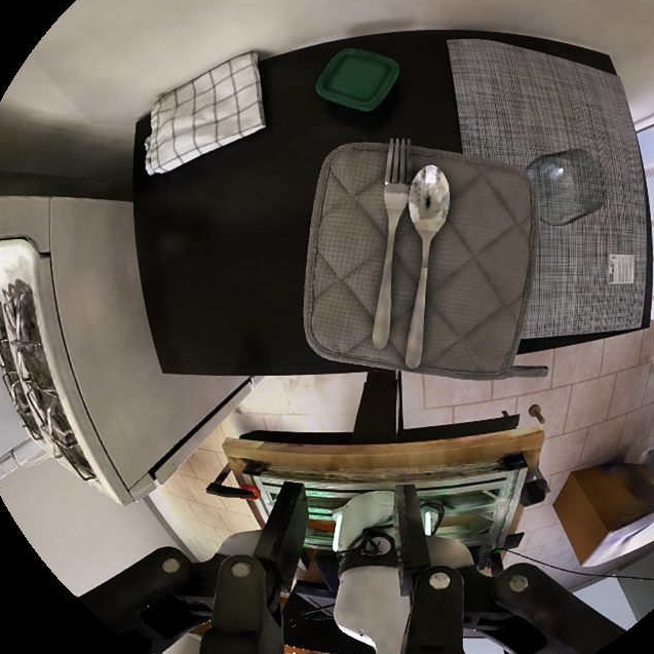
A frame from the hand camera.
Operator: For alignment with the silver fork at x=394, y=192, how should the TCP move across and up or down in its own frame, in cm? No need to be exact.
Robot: 3 cm right / 15 cm up.
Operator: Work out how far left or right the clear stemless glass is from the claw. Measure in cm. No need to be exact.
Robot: 27 cm right.
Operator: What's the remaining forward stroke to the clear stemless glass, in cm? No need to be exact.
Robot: 20 cm.
